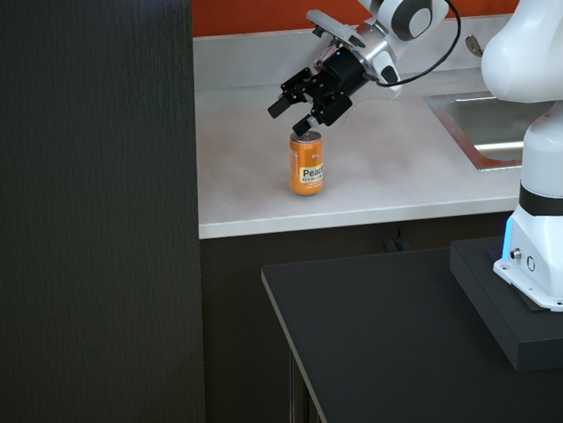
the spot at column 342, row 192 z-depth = 2.88 metres
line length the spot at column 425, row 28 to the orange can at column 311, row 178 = 0.31 metres
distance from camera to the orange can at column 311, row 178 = 2.84 metres
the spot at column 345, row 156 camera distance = 3.01 metres
